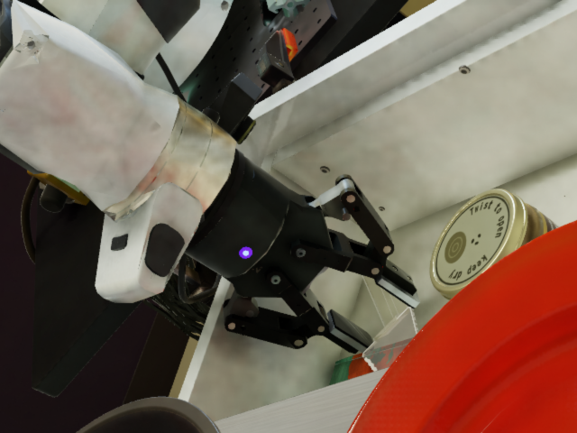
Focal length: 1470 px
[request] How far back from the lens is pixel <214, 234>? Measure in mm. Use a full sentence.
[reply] Measured from the camera, pixel <214, 234> is 939 millimetres away.
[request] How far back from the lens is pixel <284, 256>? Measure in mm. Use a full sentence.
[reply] Measured from the camera, pixel <284, 256> is 984 millimetres away.
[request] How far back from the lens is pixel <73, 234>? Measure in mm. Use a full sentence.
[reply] Measured from the camera, pixel <73, 234> is 1521 millimetres away.
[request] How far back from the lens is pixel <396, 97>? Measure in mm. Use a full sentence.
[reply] Measured from the camera, pixel <396, 97> is 997 millimetres away.
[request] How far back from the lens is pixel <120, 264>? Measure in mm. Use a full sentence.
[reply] Measured from the camera, pixel <120, 264> is 920 millimetres away.
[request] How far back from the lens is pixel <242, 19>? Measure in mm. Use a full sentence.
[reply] Measured from the camera, pixel <242, 19> is 1439 millimetres away.
